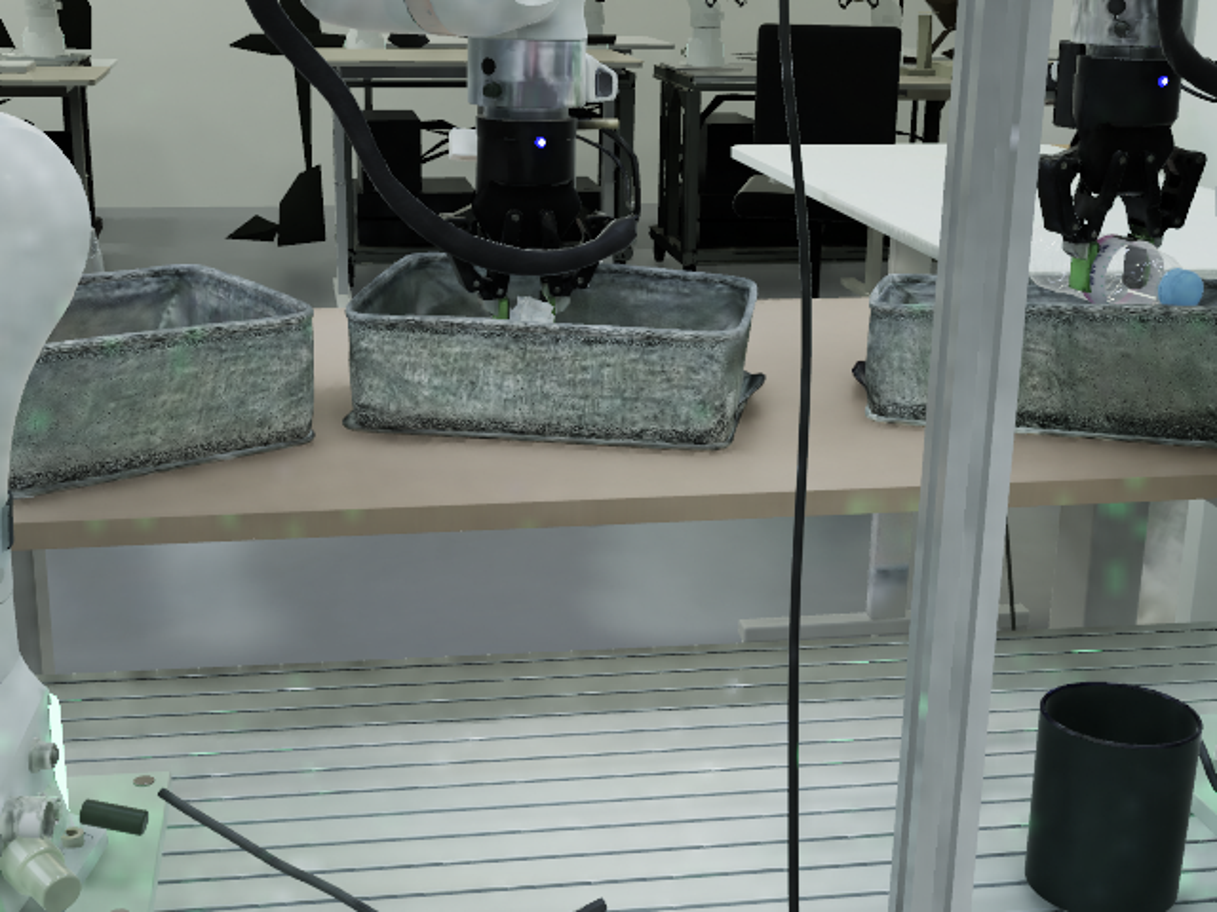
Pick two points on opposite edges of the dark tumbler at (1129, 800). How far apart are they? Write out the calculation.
Real size ≈ 7.7 cm
Edges: (1032, 791), (1190, 806)
Size in pixels = √((1190 - 1032)² + (806 - 791)²) = 159 px
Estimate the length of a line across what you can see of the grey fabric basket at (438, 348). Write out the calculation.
Real size ≈ 27.6 cm
Edges: (348, 339), (744, 362)
Size in pixels = √((744 - 348)² + (362 - 339)²) = 397 px
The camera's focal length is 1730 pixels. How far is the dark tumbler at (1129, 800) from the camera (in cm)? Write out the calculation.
Distance = focal length × real size / size in pixels = 1730 × 7.7 / 159 = 83.8 cm
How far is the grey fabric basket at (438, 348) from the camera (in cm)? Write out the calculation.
Distance = focal length × real size / size in pixels = 1730 × 27.6 / 397 = 120.3 cm
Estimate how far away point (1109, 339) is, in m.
1.22
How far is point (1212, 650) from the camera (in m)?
1.24
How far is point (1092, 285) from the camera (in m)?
1.29
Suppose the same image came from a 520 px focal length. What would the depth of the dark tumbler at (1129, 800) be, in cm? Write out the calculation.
Distance = focal length × real size / size in pixels = 520 × 7.7 / 159 = 25.2 cm
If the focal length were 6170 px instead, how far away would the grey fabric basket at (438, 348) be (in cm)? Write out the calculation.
Distance = focal length × real size / size in pixels = 6170 × 27.6 / 397 = 428.9 cm
